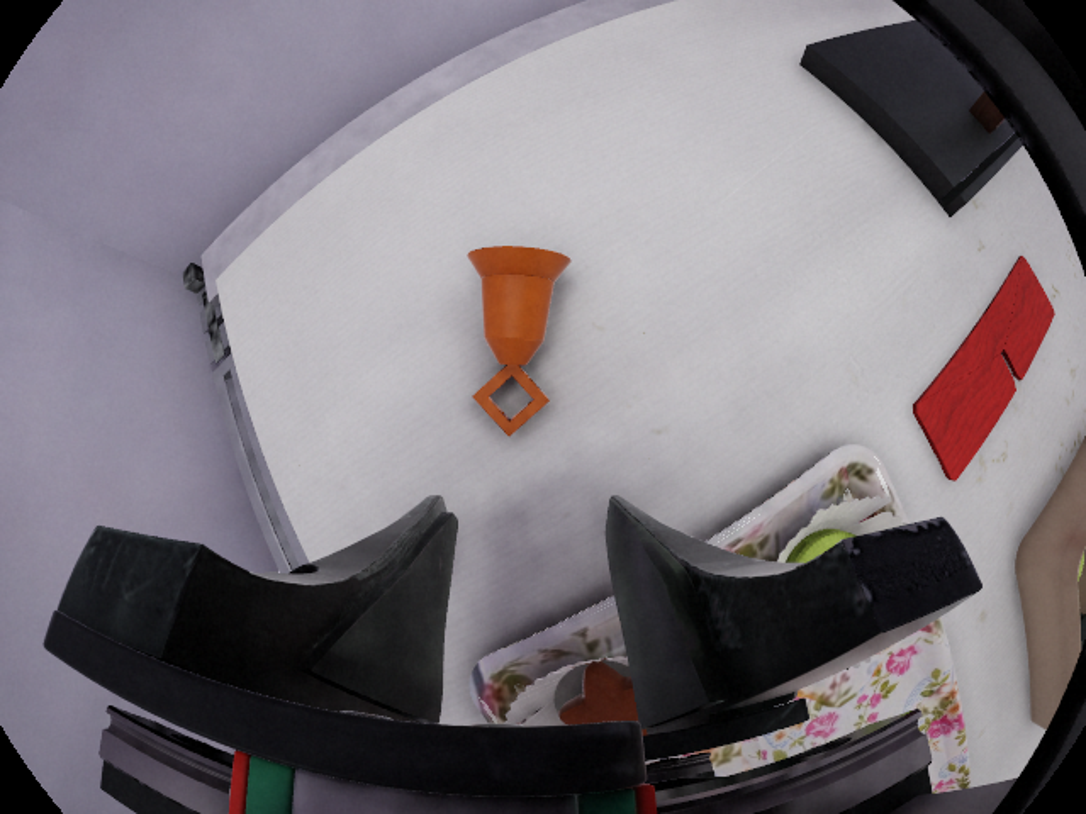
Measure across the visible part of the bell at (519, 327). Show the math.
Actual size ≈ 7.6 cm
Endpoints: (519, 246), (519, 426)
Size in pixels = 426 − 246 = 180 px
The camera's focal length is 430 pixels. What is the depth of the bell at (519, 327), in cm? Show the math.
Depth = focal length × actual size / size in pixels = 430 × 7.6 / 180 = 18.2 cm
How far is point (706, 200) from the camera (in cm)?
19.5
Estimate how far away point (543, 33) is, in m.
0.232
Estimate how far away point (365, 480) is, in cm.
20.4
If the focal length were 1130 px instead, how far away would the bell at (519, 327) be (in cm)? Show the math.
Depth = focal length × actual size / size in pixels = 1130 × 7.6 / 180 = 47.7 cm
